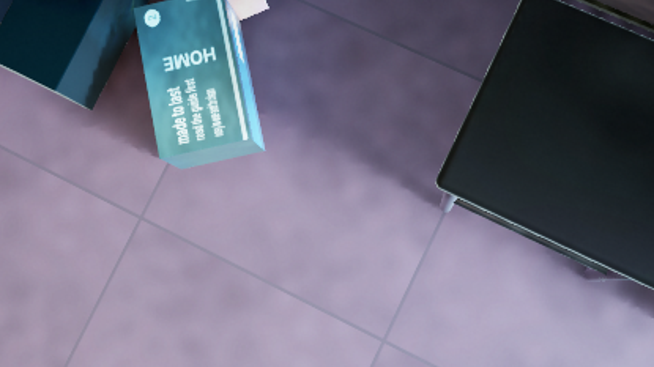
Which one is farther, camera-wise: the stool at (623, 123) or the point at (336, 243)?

The point at (336, 243)

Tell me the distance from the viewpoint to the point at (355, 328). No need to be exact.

1.9 m

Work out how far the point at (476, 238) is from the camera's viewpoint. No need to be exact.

1.9 m

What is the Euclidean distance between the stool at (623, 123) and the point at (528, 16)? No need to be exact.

0.2 m

